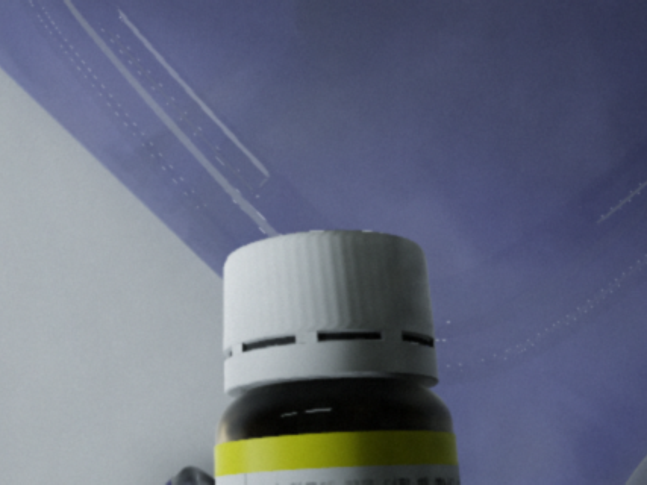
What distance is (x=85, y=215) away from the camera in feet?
0.627

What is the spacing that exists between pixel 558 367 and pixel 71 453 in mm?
101

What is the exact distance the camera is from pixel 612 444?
18.3 cm

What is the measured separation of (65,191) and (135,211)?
16 mm

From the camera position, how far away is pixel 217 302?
0.189m

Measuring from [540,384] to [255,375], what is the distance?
0.114 metres

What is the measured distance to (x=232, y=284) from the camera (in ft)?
0.293

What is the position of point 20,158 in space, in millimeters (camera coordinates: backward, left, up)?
(-192, 65, 18)

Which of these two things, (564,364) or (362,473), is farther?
(564,364)

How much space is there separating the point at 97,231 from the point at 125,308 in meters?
0.017

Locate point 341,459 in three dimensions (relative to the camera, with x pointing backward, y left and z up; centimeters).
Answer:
(-7.8, -0.2, -1.9)

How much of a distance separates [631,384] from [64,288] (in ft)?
0.386

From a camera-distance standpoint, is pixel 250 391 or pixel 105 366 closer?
pixel 250 391

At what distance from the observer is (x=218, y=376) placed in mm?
187

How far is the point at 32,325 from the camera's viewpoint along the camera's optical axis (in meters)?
0.189

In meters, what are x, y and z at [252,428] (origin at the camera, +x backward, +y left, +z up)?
(-0.081, 0.006, -0.017)

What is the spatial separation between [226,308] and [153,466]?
0.106m

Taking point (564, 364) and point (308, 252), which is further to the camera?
point (564, 364)

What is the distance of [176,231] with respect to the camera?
0.618 ft

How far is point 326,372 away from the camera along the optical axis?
0.081m

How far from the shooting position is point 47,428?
18.7 centimetres
